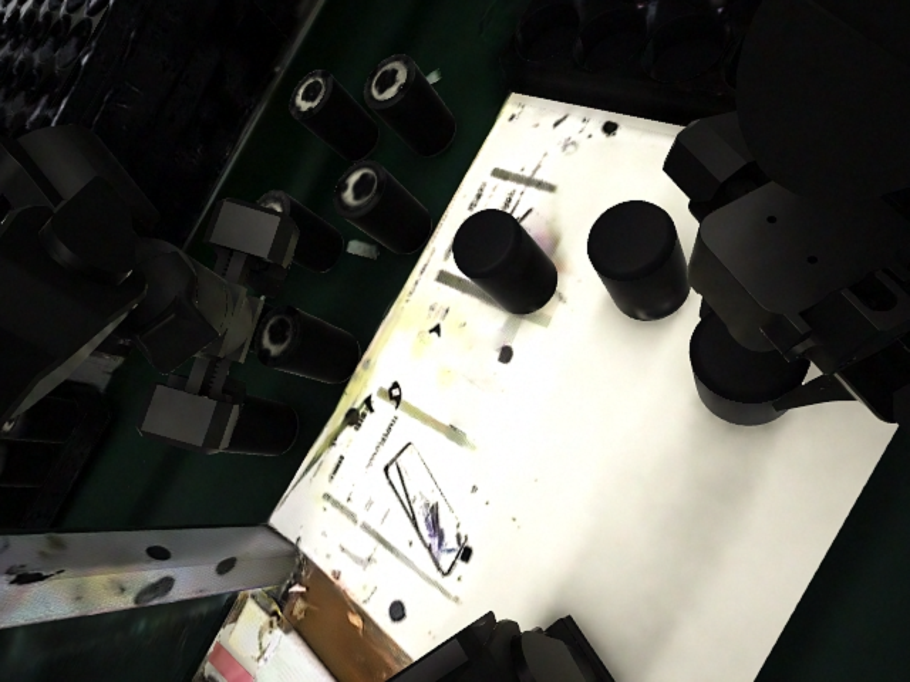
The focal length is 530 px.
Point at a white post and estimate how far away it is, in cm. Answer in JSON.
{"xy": [84, 564], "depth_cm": 36.6}
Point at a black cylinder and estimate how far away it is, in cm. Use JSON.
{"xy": [636, 240], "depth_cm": 35.1}
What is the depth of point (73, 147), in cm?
28.9
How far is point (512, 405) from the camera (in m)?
0.463
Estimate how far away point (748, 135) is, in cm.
14.4
